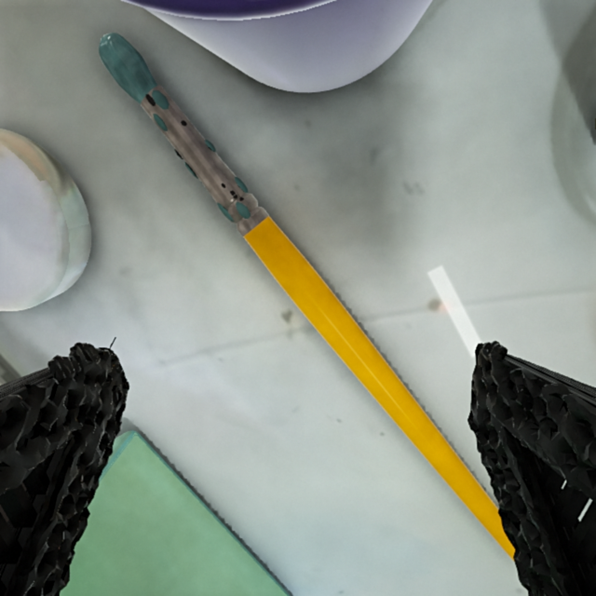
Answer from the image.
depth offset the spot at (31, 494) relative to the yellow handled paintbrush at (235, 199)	-63 millimetres.
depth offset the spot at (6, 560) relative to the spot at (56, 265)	-82 millimetres.
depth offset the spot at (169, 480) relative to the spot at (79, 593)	55 millimetres.
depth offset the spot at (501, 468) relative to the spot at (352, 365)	-72 millimetres.
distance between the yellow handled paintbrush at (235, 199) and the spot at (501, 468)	107 millimetres.
